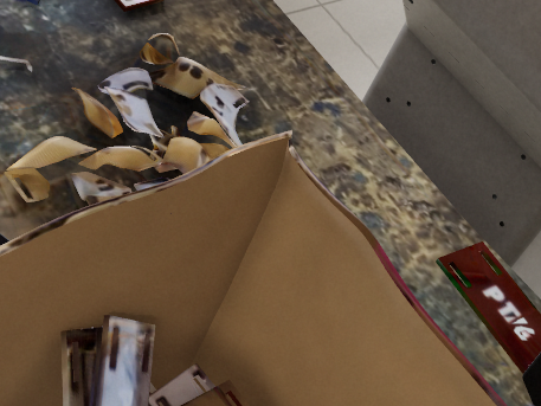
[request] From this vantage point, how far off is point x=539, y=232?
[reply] Roughly 35.5 inches
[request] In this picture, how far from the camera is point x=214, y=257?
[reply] Roughly 18.2 inches
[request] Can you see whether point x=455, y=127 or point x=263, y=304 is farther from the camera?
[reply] Point x=455, y=127
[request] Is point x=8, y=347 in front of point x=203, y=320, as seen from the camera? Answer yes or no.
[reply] Yes
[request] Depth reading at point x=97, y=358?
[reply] Roughly 17.2 inches
